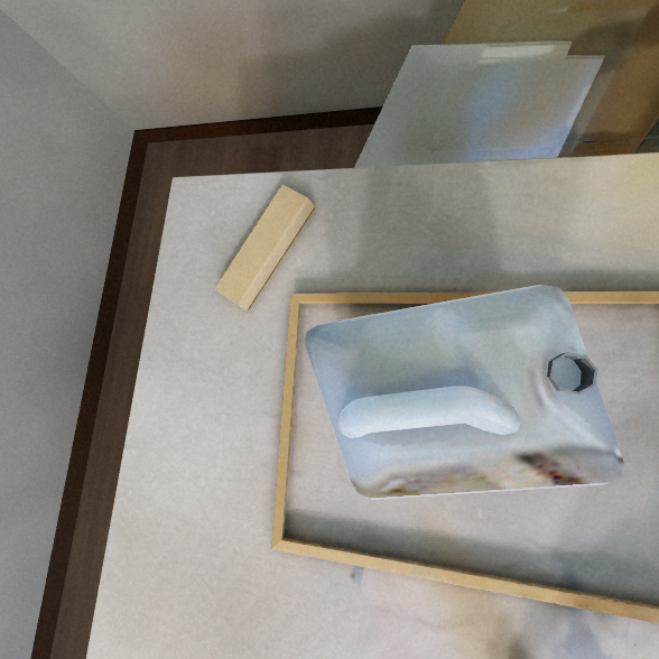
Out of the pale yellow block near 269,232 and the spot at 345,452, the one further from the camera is the pale yellow block near 269,232.
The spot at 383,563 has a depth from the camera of 38.4 centimeters.
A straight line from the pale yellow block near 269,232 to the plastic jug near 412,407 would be 36.1 centimeters long.
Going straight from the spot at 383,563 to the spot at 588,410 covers 29.0 centimeters.
